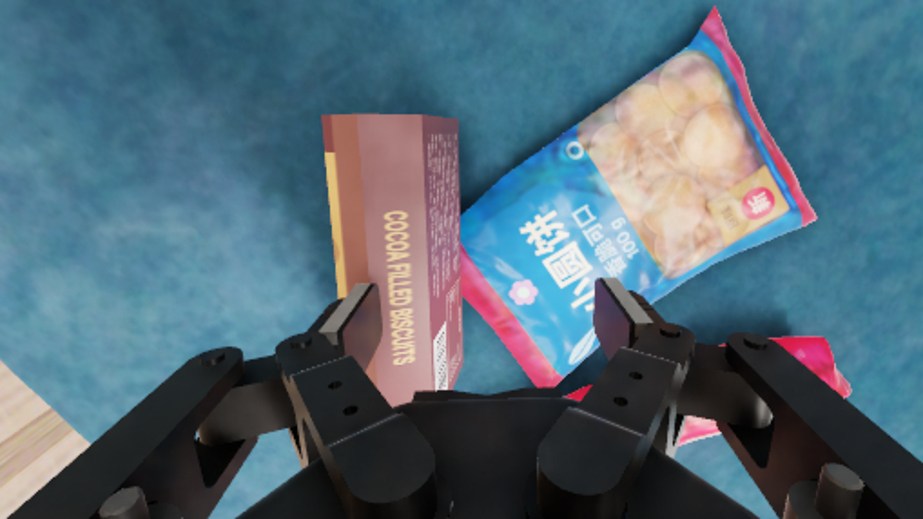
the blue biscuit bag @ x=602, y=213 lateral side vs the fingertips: right
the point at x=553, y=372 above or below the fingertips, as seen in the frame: below
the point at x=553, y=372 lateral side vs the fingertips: right
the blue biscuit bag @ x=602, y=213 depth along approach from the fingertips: 6 cm
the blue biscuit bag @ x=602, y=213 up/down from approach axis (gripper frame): up 2 cm
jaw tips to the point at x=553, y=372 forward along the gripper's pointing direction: 6 cm
